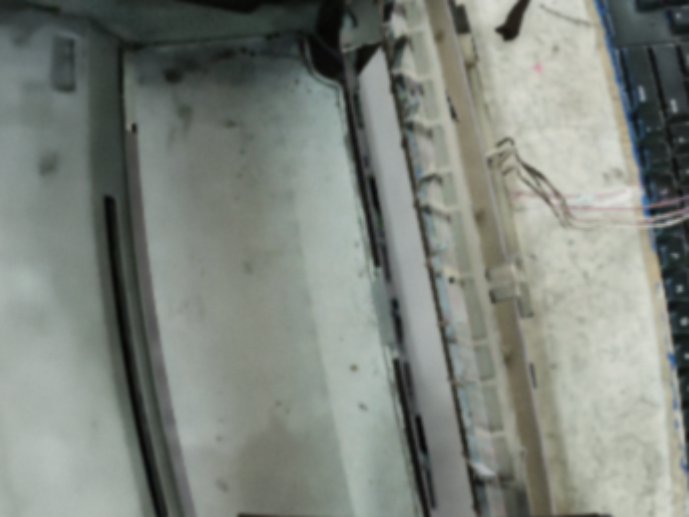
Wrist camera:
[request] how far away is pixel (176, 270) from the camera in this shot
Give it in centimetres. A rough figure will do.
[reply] around 24 cm
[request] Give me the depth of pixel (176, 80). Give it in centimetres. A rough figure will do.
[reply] around 26 cm
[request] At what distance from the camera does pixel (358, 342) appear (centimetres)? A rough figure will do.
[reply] around 24 cm
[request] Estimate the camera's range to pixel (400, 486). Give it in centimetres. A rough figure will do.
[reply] around 23 cm
